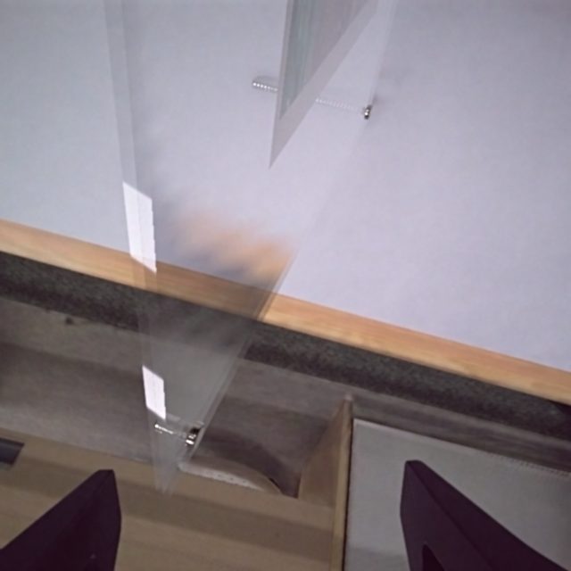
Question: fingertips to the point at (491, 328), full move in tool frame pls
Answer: Right by 0.18 meters, then down by 0.13 meters, then forward by 0.29 meters

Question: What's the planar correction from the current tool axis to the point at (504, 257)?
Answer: Right by 0.17 meters, then down by 0.06 meters

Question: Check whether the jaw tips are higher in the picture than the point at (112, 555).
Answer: Yes

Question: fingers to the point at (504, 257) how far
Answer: 0.32 meters

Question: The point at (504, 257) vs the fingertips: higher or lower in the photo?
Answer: Higher

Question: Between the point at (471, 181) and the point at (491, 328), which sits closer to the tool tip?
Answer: The point at (471, 181)

